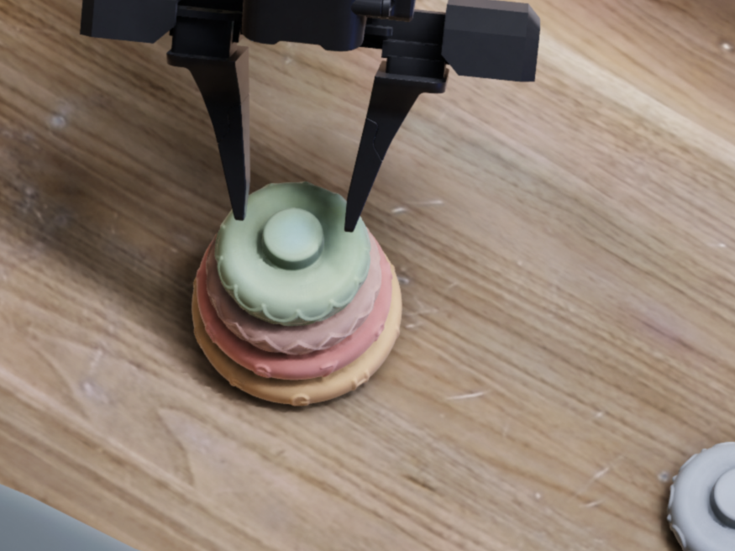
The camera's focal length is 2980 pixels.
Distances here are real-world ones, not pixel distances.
Pixel (x=627, y=495) and pixel (x=230, y=444) are 0.18m apart.
The straight-line distance between pixel (x=251, y=378) and pixel (x=204, y=460) is 0.04m.
In camera coordinates, pixel (x=230, y=444) has a depth of 1.31m.
